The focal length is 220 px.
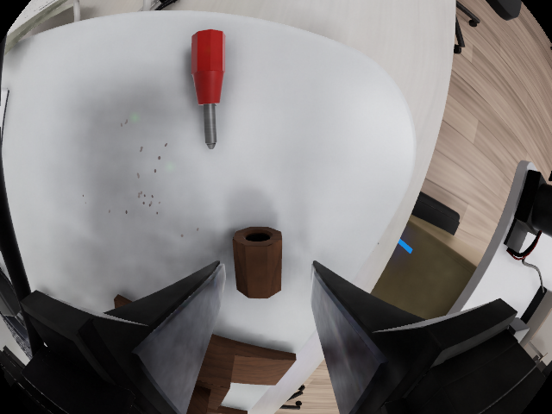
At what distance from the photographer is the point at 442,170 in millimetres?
900

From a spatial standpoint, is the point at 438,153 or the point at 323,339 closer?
the point at 323,339

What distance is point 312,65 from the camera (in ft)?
0.266

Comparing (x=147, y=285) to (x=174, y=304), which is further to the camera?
(x=147, y=285)

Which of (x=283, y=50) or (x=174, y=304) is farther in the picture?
(x=283, y=50)

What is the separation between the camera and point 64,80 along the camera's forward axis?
0.243 ft

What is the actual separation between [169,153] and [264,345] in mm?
127

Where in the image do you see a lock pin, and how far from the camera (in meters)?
(203, 59), 0.067 meters

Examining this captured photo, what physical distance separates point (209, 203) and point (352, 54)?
0.095m

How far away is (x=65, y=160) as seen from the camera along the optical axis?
8.9 cm

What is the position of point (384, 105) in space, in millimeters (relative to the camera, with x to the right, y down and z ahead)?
(50, -46, 86)

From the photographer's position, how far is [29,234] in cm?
10.2

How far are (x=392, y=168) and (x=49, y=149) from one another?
20.3 centimetres

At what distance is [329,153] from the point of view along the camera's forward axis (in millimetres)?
92

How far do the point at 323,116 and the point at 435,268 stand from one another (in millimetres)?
447

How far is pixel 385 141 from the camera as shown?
0.296 feet

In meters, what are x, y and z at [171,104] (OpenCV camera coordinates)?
(-0.047, -0.046, 0.084)

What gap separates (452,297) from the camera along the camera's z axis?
293 millimetres

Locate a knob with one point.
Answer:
[261, 252]
